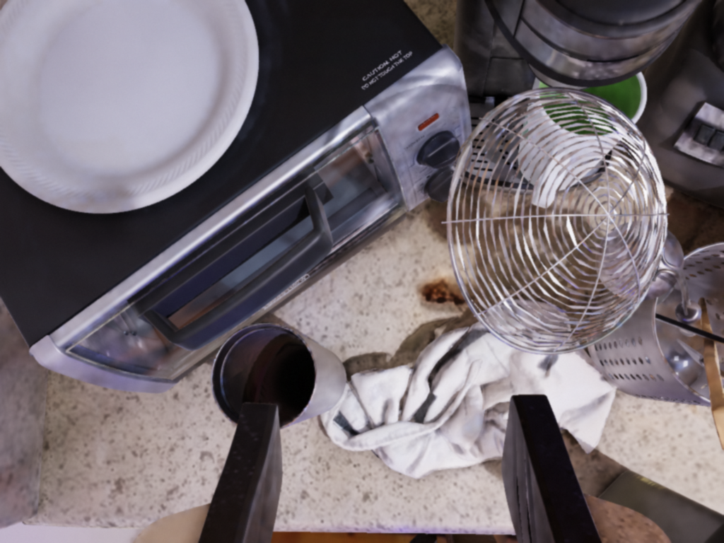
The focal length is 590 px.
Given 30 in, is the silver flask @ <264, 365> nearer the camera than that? Yes
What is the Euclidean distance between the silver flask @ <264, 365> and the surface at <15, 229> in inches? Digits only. 9.1
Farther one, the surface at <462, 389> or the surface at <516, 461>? surface at <462, 389>
